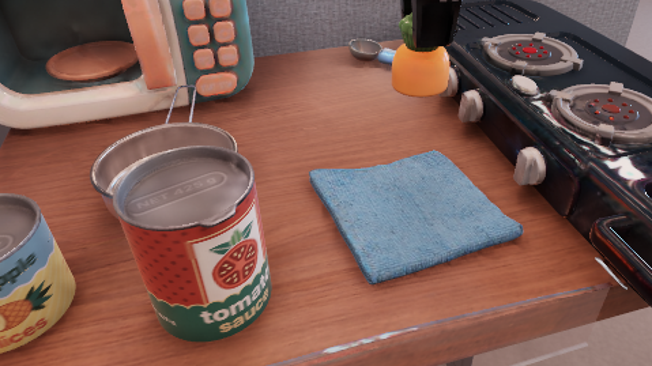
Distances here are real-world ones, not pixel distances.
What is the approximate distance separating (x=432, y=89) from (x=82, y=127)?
0.317 m

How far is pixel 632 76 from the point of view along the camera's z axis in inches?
15.94

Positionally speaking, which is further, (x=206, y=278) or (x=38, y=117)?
(x=38, y=117)

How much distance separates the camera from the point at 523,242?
1.039 feet

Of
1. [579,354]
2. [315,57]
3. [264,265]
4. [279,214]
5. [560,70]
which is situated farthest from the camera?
[579,354]

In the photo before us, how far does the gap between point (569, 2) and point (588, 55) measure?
0.229m

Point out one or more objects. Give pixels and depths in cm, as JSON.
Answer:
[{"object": "tomato sauce can", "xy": [237, 272], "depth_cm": 25.2}, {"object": "blue folded cloth", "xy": [411, 212], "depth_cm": 33.2}]

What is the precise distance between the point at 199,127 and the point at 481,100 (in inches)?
8.91

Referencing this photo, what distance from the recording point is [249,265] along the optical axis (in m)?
0.258

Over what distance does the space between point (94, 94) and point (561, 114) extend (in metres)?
0.384

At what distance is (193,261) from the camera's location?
23.6cm

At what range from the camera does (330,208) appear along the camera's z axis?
1.129 ft

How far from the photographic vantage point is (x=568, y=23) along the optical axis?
1.624ft

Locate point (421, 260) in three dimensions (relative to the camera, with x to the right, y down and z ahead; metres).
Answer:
(0.057, 0.046, 0.297)

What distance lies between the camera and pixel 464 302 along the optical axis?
0.927 feet

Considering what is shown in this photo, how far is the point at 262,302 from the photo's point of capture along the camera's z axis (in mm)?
281

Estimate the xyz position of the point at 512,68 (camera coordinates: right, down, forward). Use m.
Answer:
(0.158, -0.096, 0.411)

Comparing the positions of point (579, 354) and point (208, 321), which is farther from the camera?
point (579, 354)
